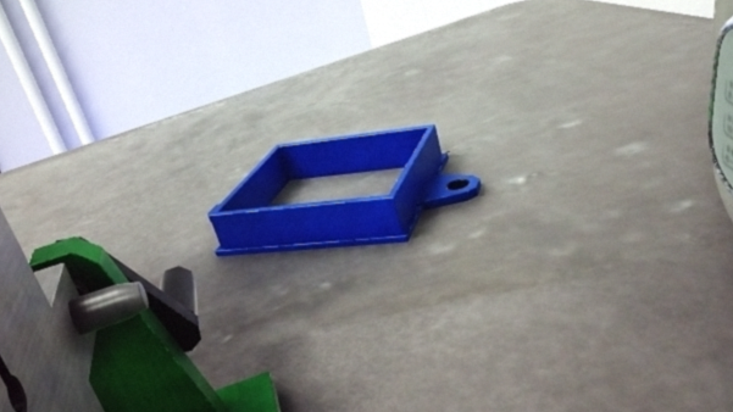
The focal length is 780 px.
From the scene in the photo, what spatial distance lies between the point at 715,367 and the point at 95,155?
596mm

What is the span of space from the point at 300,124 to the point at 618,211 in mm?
328

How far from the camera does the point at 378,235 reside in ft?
1.400

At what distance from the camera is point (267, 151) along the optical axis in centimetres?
61.5

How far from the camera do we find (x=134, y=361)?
28.3 cm

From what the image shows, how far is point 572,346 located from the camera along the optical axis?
30.7 cm

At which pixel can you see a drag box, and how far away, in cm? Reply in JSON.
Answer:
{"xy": [332, 221], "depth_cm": 43.2}

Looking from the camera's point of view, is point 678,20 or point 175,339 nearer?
point 175,339

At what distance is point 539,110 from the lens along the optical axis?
548 mm

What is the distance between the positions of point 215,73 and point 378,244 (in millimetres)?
1100

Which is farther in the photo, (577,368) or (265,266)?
(265,266)

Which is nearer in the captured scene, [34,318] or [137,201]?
[34,318]

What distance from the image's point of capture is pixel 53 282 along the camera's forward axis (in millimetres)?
248

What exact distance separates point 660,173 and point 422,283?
14.7 centimetres

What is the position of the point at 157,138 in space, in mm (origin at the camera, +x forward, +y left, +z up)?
(728, 192, 62)

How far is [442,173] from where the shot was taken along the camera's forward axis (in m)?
0.492

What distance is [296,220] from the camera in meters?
0.439

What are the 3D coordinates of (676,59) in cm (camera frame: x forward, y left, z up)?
(57.2, -22.8, 10.8)
